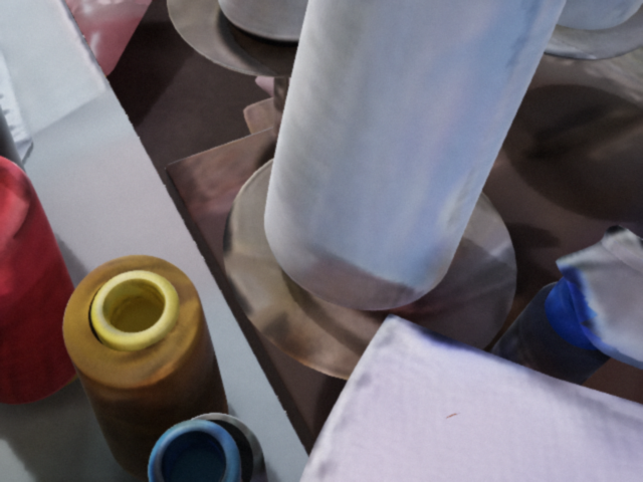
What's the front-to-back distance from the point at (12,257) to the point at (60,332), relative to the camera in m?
0.047 m.
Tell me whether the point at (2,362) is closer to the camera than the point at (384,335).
No.
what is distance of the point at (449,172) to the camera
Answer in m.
0.157 m.
